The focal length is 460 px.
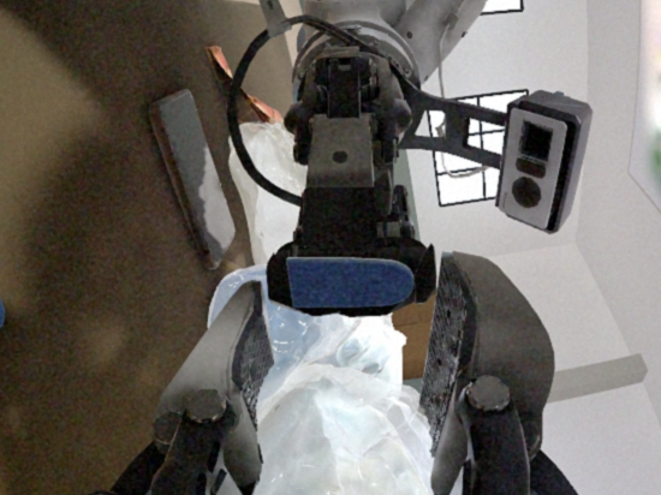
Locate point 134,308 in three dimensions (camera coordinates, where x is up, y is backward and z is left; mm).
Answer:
(-42, -304, 140)

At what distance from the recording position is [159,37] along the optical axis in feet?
1.261

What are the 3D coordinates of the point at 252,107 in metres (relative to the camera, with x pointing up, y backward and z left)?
(0.172, -0.544, 0.096)

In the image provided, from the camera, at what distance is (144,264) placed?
32.7 centimetres

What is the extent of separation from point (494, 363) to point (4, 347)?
219 mm

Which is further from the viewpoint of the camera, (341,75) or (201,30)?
(201,30)

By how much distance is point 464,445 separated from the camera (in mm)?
80

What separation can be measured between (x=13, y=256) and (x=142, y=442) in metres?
0.154

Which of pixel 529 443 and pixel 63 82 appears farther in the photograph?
pixel 63 82

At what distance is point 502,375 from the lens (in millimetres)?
83

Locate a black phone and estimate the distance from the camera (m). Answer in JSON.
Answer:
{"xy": [200, 215], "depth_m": 0.411}

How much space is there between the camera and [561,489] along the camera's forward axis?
2.99 inches

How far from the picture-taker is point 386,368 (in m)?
0.562

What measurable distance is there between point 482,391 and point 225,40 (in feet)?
1.962

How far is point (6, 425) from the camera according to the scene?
17.2 centimetres

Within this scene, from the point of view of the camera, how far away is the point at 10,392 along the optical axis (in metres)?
0.180

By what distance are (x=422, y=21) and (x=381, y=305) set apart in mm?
238

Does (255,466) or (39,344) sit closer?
(255,466)
